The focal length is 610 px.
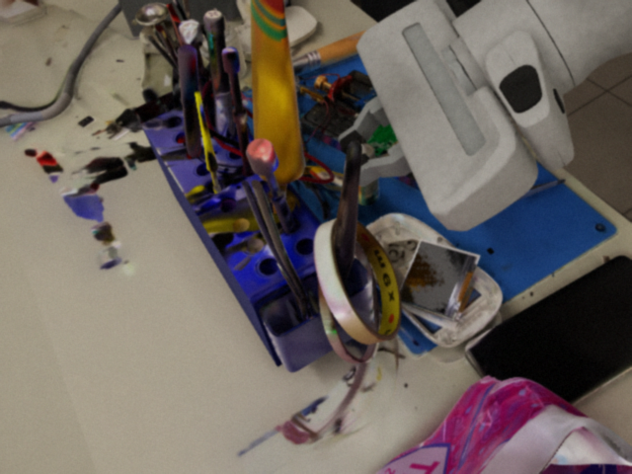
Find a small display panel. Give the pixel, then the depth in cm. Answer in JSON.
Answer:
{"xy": [444, 282], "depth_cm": 47.6}

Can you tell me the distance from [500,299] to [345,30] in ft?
1.315

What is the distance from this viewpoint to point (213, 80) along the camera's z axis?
0.452m

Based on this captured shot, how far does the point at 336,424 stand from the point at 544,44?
0.967 feet

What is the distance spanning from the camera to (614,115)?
1.656 metres

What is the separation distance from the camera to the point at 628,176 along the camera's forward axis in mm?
1533

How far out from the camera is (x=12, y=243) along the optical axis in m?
0.582

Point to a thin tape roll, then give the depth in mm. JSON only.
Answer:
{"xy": [334, 333], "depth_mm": 391}

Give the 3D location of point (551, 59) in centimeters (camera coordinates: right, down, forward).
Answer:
(15.4, -11.6, 40.0)

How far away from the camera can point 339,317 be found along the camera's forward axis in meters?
0.386

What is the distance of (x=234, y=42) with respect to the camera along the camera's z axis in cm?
65.1

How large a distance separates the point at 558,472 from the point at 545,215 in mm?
270

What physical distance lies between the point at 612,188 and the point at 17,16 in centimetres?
134.5

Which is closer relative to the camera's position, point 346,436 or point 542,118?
point 542,118

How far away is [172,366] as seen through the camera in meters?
0.484

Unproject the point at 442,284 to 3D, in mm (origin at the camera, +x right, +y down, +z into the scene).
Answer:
(99, 37, 476)

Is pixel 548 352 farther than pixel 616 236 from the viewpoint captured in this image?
No

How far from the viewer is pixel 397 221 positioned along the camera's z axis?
514mm

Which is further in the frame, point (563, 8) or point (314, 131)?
point (314, 131)
